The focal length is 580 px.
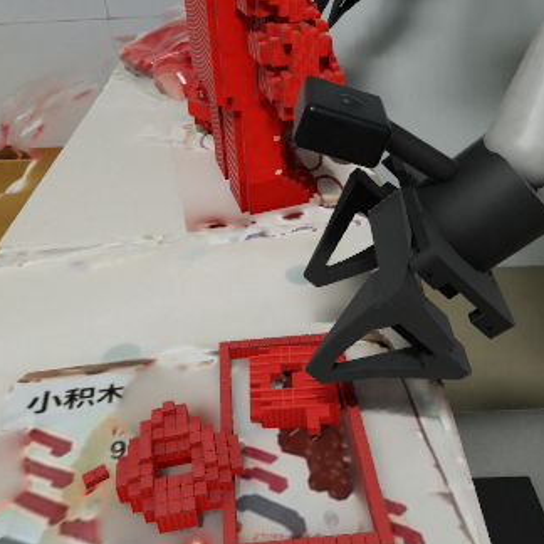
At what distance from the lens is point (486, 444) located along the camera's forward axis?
99.9 centimetres

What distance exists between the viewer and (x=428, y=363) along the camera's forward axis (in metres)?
0.29

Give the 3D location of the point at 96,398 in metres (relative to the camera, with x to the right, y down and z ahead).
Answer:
(-0.121, 0.081, 0.416)

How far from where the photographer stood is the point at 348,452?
379 millimetres

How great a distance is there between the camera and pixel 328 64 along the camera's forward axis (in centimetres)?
44.4

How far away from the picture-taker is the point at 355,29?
1.19 m

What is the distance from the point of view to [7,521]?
0.35 metres

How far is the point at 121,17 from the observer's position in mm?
1179

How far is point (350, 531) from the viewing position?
343 mm

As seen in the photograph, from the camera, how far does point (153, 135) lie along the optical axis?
0.74m
